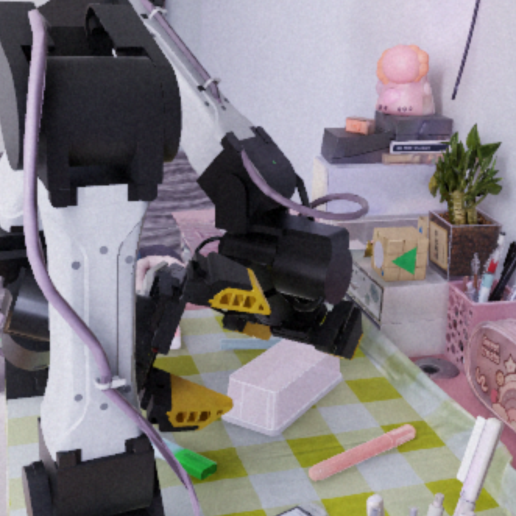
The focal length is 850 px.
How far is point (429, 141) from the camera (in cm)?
116.2
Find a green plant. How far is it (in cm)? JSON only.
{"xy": [460, 226], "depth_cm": 104.5}
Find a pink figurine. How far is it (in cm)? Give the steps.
Pixel: (417, 100)
Edge pixels: (404, 45), (404, 116)
Apparent span = 116 − 45 = 71 px
Actual span ≈ 9.4 cm
Distance from the camera = focal length × actual span ÷ apparent span = 850 × 9.4 ÷ 71 = 112.5 cm
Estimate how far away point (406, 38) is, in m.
1.299
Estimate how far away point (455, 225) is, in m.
1.076
